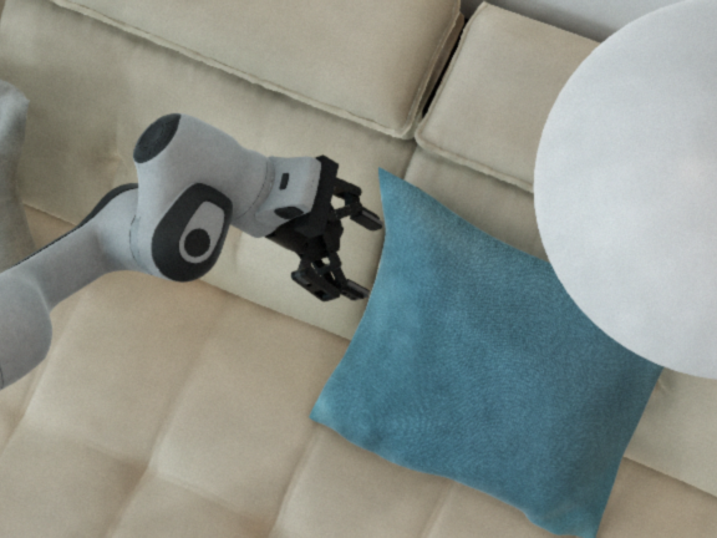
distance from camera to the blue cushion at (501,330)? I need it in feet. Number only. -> 7.6
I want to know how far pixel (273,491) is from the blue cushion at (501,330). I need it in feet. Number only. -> 1.5
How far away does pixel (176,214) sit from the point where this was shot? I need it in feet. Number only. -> 6.7
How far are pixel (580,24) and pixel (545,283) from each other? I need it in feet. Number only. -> 1.1
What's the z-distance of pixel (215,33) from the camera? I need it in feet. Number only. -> 7.8
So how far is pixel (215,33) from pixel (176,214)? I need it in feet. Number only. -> 1.4
